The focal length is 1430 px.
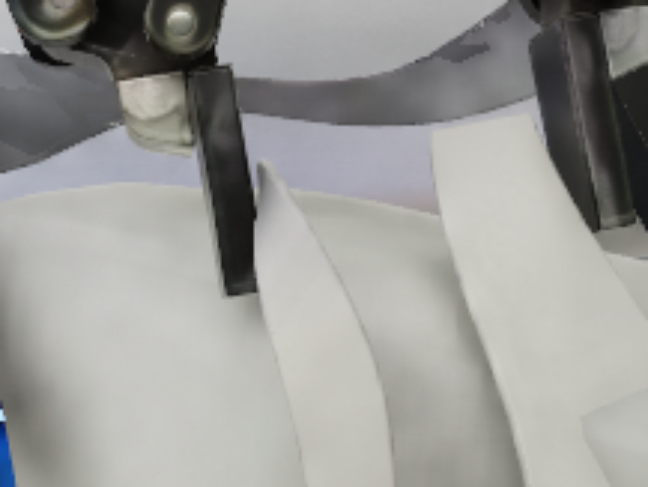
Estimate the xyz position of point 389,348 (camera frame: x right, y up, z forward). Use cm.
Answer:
(1.1, -1.8, 24.2)

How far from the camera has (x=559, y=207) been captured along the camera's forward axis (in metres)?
0.244

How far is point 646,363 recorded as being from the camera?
230 mm

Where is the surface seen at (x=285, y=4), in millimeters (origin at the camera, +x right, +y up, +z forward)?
(-17, 104, 621)

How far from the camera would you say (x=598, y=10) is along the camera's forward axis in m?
0.243

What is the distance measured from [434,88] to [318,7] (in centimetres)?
27.7

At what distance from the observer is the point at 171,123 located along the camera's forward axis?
23.3 centimetres

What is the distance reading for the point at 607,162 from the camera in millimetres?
238

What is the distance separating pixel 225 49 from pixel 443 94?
25.2 centimetres

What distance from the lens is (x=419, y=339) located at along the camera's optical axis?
0.793 ft

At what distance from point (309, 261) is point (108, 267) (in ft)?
0.228

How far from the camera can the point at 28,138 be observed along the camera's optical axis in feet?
1.120

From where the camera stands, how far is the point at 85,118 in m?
0.341

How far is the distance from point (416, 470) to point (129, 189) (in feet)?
0.352

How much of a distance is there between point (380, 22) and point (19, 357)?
1.136 feet

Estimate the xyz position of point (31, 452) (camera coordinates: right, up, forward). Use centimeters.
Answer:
(-5.9, -4.2, 29.5)

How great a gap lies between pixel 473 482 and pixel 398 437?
0.051 feet

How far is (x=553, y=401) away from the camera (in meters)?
0.224
